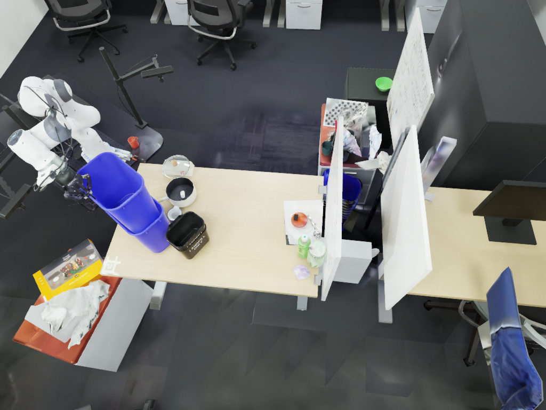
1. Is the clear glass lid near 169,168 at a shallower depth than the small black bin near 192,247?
nope
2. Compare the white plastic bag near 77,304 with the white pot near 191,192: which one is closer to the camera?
The white plastic bag is closer to the camera.
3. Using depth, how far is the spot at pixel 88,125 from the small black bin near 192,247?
About 0.89 m, straight-line.
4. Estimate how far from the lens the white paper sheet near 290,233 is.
The depth is 1.94 m.
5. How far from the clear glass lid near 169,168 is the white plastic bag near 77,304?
About 0.87 m.
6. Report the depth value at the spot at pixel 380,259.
That's 2.59 m.
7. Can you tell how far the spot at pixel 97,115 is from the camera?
Looks like 1.92 m.
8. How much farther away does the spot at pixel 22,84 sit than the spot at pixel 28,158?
0.21 m behind.
